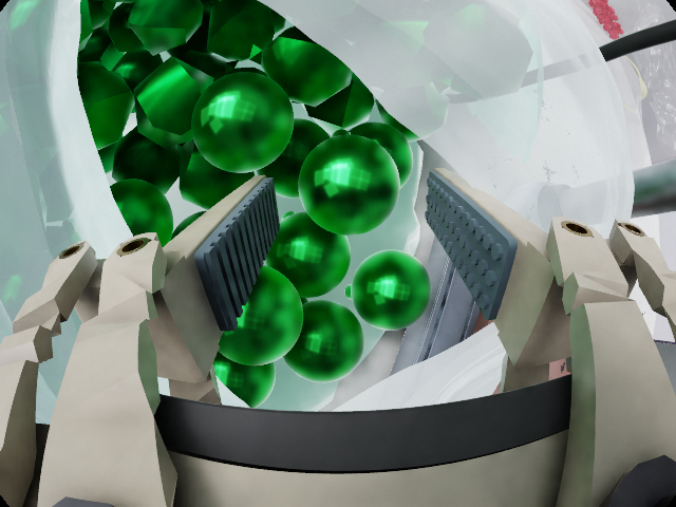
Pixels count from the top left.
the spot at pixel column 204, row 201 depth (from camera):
0.112 metres
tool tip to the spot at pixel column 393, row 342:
0.092 metres
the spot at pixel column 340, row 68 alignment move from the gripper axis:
left 0.004 metres, up 0.047 metres
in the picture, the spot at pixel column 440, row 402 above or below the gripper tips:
below
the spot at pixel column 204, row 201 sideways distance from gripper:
left 0.062 metres
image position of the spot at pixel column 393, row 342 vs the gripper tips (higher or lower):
lower
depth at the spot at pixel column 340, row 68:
0.093 metres
